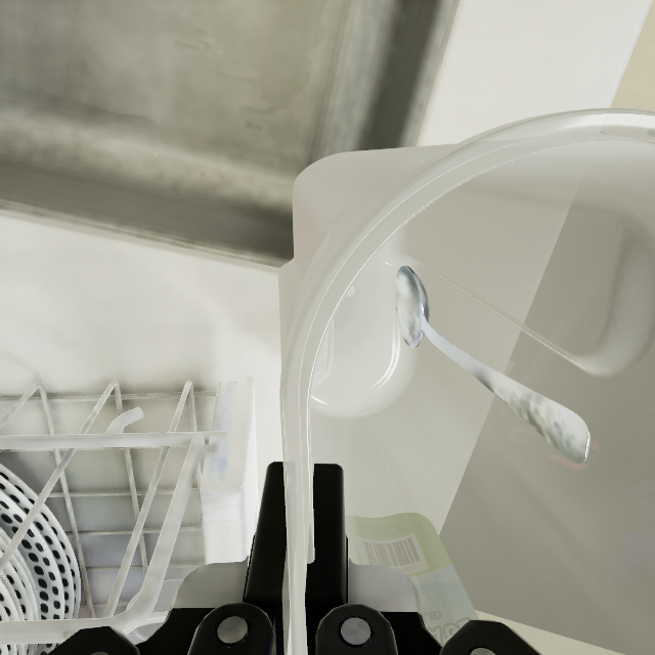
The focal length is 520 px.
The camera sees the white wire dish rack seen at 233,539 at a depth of 21.0cm.
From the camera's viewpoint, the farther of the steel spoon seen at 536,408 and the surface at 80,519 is the surface at 80,519.
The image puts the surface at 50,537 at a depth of 33.4cm.
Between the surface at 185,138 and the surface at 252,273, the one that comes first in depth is the surface at 252,273.
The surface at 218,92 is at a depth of 39.8cm.
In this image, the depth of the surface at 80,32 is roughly 37.7cm.
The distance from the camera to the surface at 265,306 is 31.8cm.
